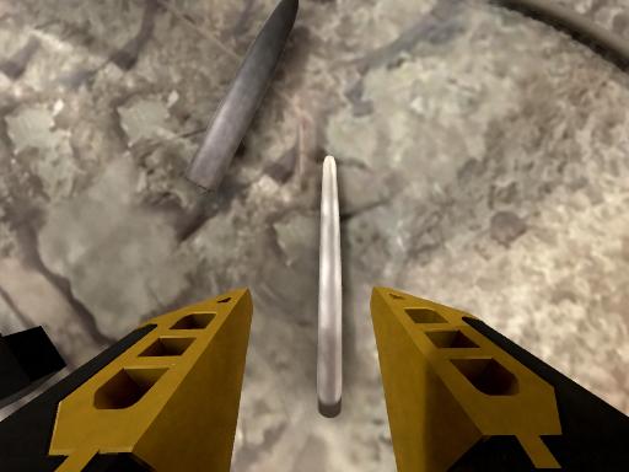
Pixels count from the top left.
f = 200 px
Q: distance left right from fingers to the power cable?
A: Right by 19.4 cm
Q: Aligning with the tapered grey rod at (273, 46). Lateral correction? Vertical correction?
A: Left by 2.6 cm, up by 11.3 cm
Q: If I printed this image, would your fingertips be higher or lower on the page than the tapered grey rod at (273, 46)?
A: Lower
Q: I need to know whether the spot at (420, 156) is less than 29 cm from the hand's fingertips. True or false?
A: True
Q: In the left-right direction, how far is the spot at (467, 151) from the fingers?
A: Right by 11.9 cm
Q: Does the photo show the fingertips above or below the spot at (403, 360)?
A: Above
